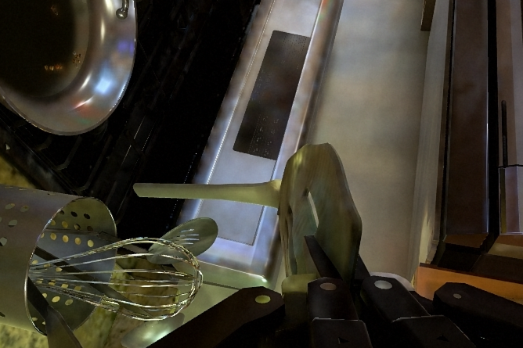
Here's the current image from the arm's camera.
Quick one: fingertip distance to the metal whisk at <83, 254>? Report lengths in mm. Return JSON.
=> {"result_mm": 323}
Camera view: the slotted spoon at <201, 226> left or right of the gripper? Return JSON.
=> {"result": "left"}
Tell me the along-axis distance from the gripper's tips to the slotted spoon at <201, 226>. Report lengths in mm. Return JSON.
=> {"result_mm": 310}
